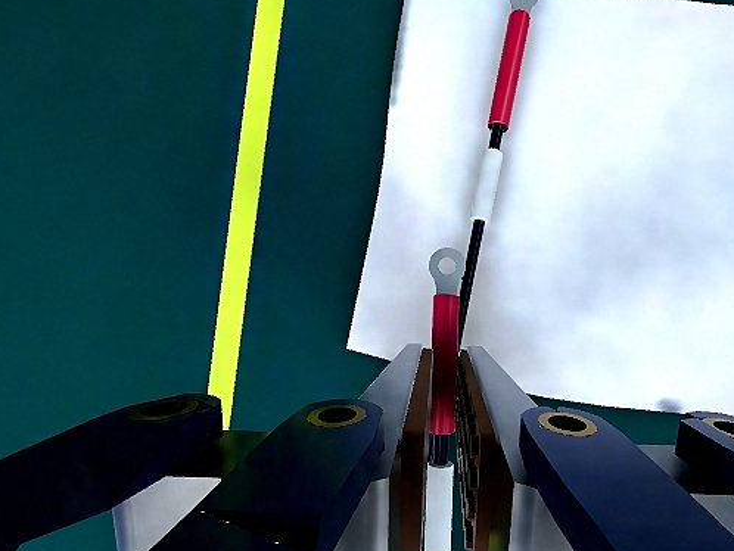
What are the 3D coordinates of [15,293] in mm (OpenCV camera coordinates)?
(-137, 13, 182)

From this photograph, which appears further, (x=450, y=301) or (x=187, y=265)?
(x=187, y=265)

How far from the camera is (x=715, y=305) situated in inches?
4.02

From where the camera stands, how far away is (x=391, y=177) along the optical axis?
141 millimetres

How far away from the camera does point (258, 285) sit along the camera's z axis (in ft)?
0.507

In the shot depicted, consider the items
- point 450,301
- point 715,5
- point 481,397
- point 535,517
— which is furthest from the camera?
point 715,5

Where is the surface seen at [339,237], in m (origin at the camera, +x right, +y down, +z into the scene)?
(-0.007, -0.012, 0.149)

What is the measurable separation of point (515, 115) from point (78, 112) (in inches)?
6.86

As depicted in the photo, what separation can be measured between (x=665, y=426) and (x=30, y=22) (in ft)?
0.982

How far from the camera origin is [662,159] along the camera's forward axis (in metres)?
0.115

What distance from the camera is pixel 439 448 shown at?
89 mm

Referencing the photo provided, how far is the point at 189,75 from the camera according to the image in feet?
0.573

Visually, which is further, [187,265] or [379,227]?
[187,265]

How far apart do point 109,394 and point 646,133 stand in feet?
0.760

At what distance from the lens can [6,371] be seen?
0.585 ft

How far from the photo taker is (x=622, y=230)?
115mm

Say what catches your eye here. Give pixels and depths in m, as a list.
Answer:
- wire (501, 105): 0.126 m

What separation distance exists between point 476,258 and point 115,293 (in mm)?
146
